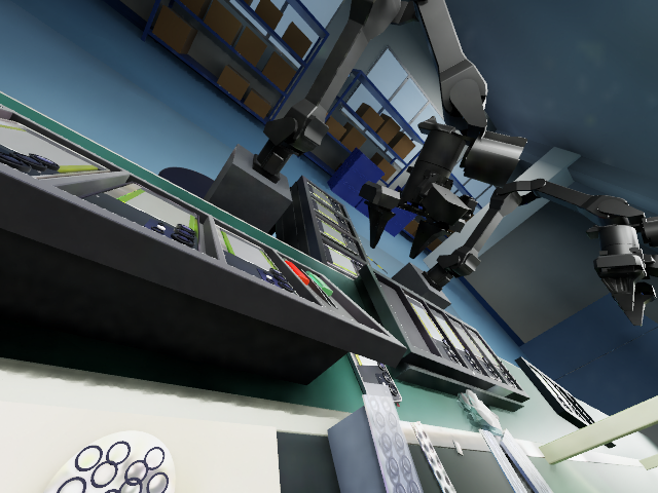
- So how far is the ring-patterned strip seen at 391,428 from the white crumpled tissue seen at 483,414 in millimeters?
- Estimated: 365 mm.
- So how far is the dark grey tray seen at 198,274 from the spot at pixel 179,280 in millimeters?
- Estimated: 12 mm.
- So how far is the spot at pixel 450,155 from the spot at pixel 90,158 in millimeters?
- Estimated: 451 mm.
